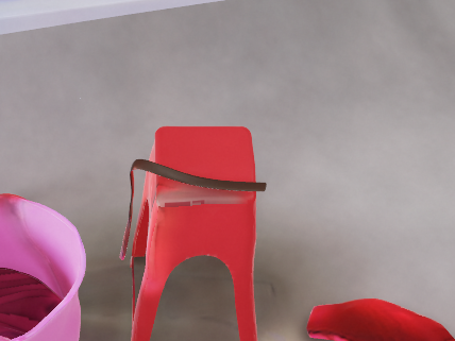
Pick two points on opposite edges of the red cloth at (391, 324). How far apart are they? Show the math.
Actual size ~ 32.9 cm
Endpoints: (309, 316), (448, 331)
Size in pixels = sqrt((448 - 309)**2 + (331 - 316)**2) = 140 px
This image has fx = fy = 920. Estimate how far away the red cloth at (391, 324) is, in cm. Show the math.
Depth = focal length * actual size / size in pixels = 920 * 32.9 / 140 = 216.2 cm
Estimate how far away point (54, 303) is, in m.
2.096
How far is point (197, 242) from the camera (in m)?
1.852
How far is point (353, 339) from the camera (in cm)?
214.5
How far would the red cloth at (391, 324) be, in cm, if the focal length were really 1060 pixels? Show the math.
Depth = focal length * actual size / size in pixels = 1060 * 32.9 / 140 = 249.1 cm
